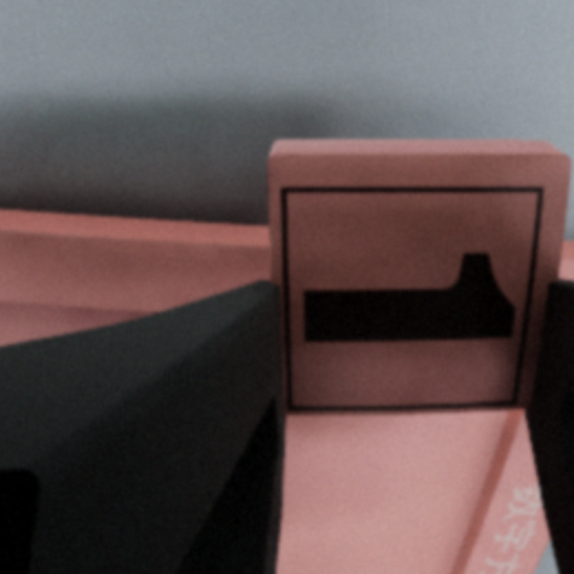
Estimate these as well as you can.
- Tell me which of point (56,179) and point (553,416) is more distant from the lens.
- Point (56,179) is the more distant one.
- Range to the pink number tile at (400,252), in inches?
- The depth is 2.6in.
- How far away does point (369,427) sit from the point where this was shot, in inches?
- The depth is 5.9in.
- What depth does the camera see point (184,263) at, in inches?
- It's about 4.7in away.
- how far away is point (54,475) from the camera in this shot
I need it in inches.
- The depth is 0.7in.
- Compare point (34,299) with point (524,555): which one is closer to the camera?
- Point (34,299) is closer.
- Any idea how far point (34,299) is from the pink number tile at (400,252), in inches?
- It comes to 3.1in.
